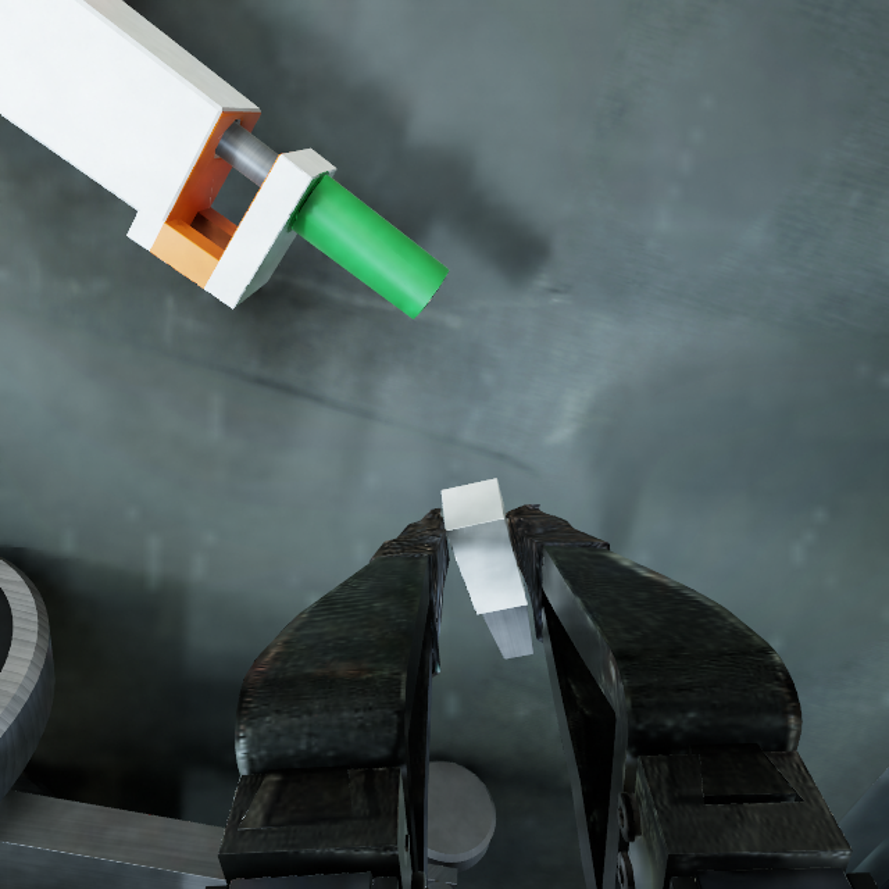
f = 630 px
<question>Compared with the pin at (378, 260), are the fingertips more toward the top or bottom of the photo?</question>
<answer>The fingertips are nearer the bottom of the photo than the pin at (378, 260).</answer>
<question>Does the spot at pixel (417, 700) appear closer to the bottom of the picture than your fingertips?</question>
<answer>Yes.</answer>
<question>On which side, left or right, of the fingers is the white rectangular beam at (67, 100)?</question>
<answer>From the hand's current position, the white rectangular beam is to the left.</answer>
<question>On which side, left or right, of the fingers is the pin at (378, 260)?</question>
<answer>From the hand's current position, the pin at (378, 260) is to the left.</answer>
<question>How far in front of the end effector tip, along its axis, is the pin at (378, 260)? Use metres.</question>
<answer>Only counting the approach direction, the pin at (378, 260) is forward of the fingertip plane by 0.020 metres.</answer>
